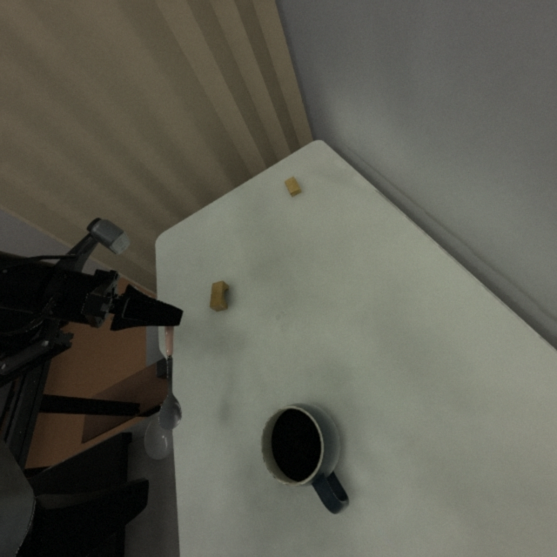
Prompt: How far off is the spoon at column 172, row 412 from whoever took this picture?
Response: 0.318 m

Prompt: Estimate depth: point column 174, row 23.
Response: 0.580 m

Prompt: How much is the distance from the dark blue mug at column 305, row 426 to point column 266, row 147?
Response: 0.849 m

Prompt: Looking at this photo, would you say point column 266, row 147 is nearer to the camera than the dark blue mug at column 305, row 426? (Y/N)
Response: N

